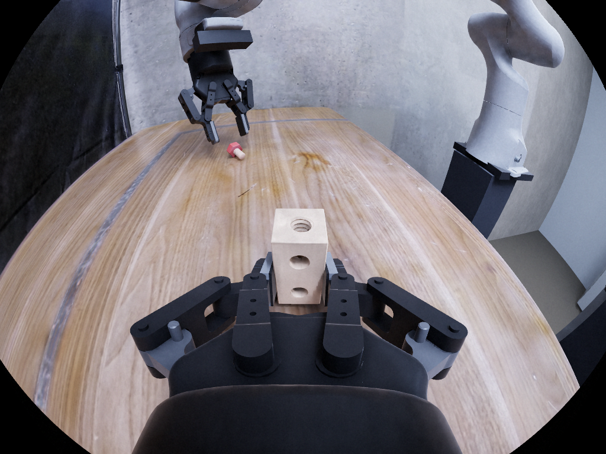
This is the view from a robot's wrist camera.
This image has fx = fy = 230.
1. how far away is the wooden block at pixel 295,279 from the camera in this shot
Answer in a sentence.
I'd say 5.3 inches.
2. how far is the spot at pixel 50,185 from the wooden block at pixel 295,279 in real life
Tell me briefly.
Around 23.5 inches, point to point.
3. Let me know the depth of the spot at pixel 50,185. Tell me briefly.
11.1 inches.
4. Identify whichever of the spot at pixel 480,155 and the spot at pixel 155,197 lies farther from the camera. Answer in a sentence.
The spot at pixel 480,155 is farther.
